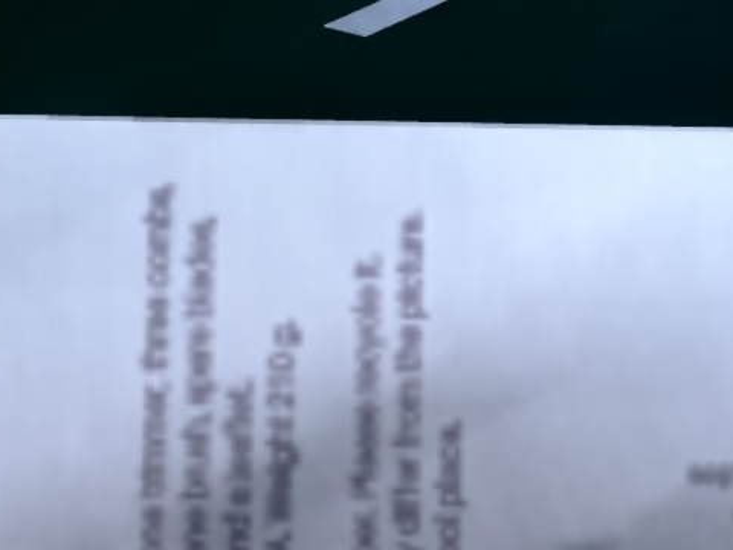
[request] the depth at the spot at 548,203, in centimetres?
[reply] 11.6
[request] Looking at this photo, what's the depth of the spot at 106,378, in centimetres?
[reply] 11.7
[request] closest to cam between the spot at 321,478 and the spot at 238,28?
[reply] spot at 321,478
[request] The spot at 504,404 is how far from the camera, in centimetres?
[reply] 11.6
